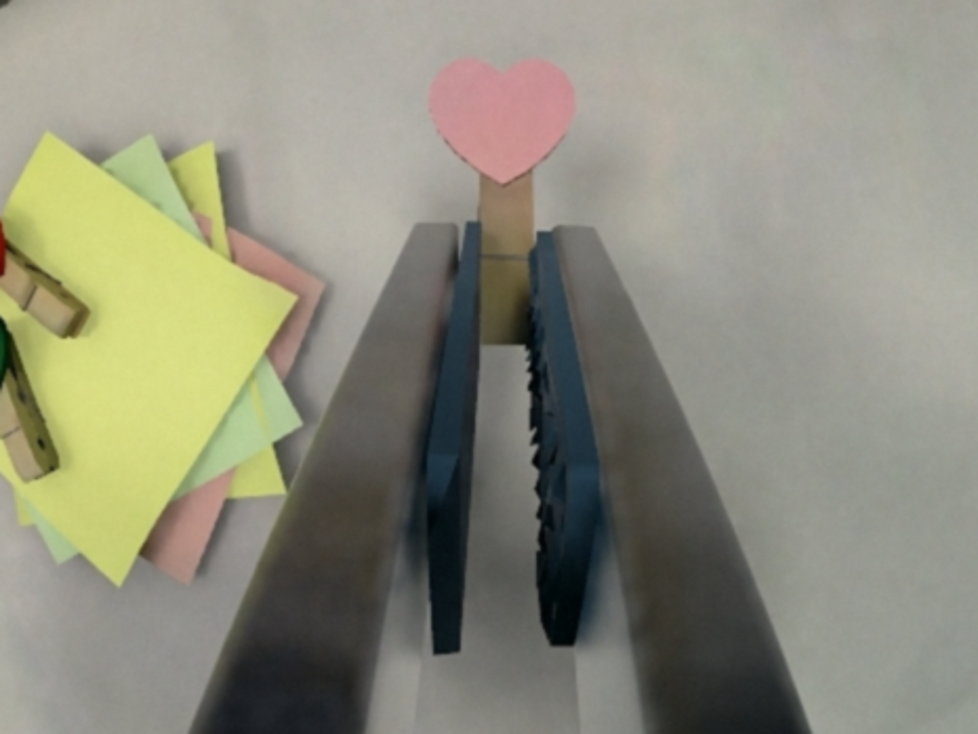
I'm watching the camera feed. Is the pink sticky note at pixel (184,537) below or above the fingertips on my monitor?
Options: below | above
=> below
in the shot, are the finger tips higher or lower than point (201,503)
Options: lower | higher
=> higher
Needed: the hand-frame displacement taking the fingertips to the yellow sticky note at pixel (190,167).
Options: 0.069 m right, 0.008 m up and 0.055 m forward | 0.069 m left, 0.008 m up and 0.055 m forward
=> 0.069 m left, 0.008 m up and 0.055 m forward
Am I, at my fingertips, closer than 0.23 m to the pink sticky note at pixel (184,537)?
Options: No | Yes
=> Yes
